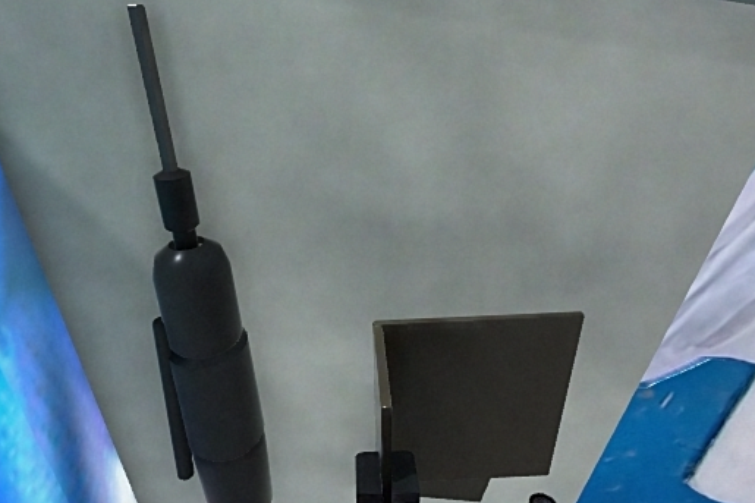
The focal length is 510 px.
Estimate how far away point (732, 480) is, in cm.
148.2
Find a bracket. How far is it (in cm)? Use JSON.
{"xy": [494, 398], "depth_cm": 18.6}
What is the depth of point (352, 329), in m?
0.243
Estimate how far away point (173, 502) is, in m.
0.302
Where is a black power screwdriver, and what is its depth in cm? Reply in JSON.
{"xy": [238, 448], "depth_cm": 23.6}
